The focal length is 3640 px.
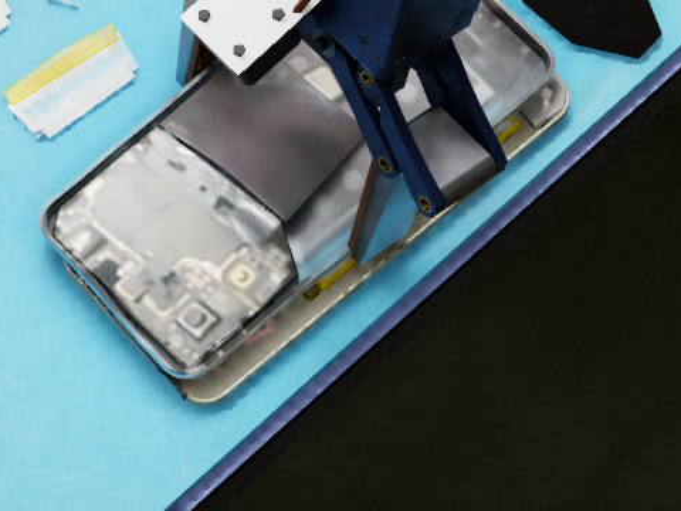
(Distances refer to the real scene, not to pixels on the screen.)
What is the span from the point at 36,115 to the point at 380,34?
0.558 feet

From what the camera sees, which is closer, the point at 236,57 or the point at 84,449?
the point at 236,57

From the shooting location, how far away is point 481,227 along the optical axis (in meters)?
1.202

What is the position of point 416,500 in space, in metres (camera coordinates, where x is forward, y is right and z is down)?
(1.949, 0.041, 0.131)

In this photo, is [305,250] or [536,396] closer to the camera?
[305,250]

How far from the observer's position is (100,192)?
3.872 ft

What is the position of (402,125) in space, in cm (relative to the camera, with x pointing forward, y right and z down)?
(110.9, 1.9, -4.0)

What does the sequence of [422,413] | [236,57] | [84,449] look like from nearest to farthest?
[236,57], [84,449], [422,413]

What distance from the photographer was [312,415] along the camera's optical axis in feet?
3.927

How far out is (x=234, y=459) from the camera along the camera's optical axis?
1.173 m

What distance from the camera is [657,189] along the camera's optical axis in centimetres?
201.7

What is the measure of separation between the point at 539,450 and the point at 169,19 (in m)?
0.779

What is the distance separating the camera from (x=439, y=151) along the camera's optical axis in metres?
1.124

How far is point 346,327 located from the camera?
118.5 centimetres

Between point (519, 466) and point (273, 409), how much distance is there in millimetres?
795

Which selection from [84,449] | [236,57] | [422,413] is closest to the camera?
[236,57]

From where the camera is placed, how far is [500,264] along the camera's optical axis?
1998mm

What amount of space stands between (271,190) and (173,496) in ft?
0.343

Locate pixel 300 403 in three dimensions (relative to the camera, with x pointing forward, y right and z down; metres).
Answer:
(1.180, -0.013, 0.048)

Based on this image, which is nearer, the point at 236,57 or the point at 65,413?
the point at 236,57

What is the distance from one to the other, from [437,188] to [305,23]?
66 mm

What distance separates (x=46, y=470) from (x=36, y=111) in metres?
0.124

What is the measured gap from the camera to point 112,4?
1.223m
